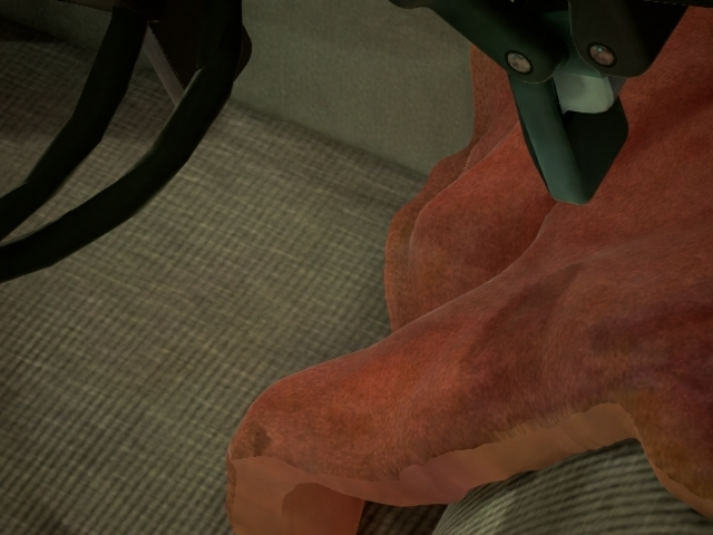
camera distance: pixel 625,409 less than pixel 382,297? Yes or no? Yes.
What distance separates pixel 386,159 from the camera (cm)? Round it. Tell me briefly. Close to 118 cm.
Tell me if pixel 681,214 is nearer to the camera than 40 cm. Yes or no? No.
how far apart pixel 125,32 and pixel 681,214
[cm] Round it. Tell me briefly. 54 cm
